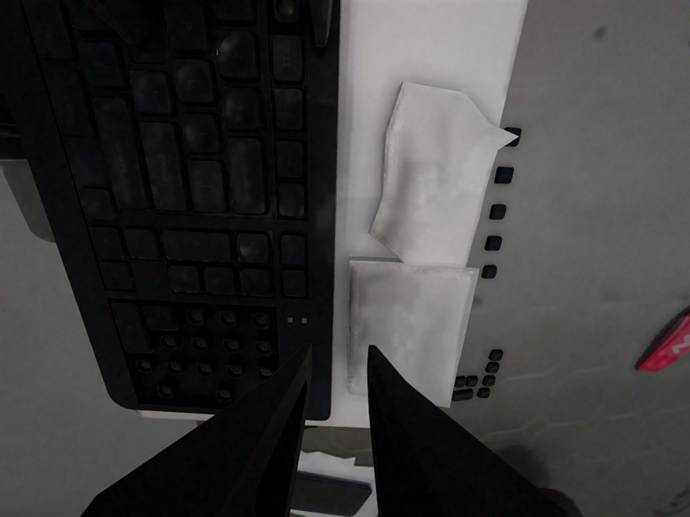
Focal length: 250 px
Prompt: Estimate the camera's range to point (106,286).
Response: 5 inches

Prompt: So how far away from us is the white irregular sheet at pixel (436,143) in this picture?
A: 10 inches
B: 5 inches
Response: B

Prompt: Which has the larger depth value, the red wrapper at pixel (666,355) or point (236,459)?
A: point (236,459)
B: the red wrapper at pixel (666,355)
Response: B

Prompt: How far from the camera would you say point (492,5) is?
Response: 4 inches

Prompt: Depth to point (154,405), please.
A: 7 inches
B: 14 inches
C: 3 inches
D: 31 inches
Response: A

Prompt: How far is point (335,264) from where the picture was taken?
A: 6 inches
B: 12 inches
C: 26 inches
D: 3 inches
Response: A

